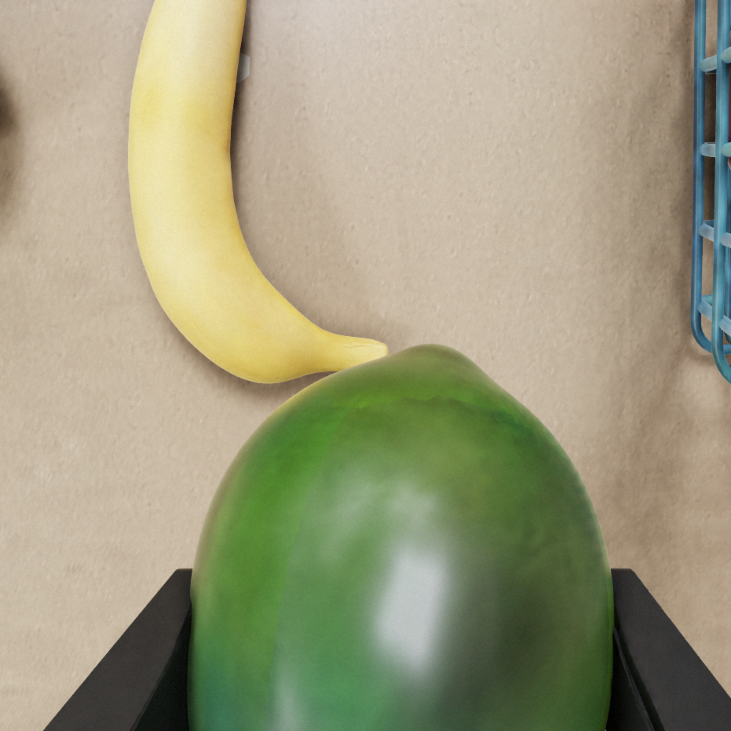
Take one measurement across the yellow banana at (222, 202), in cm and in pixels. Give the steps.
True size: about 12.4 cm
Edges: (148, 19), (294, 378)
Size in pixels = sqrt((294 - 148)^2 + (378 - 19)^2) = 388 px
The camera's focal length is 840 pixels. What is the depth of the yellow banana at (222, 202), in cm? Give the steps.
Distance = focal length * true size / size in pixels = 840 * 12.4 / 388 = 26.8 cm
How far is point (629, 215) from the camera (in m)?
0.332
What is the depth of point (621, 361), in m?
0.344
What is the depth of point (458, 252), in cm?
32.3
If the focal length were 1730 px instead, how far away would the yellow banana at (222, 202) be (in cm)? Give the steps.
Distance = focal length * true size / size in pixels = 1730 * 12.4 / 388 = 55.3 cm
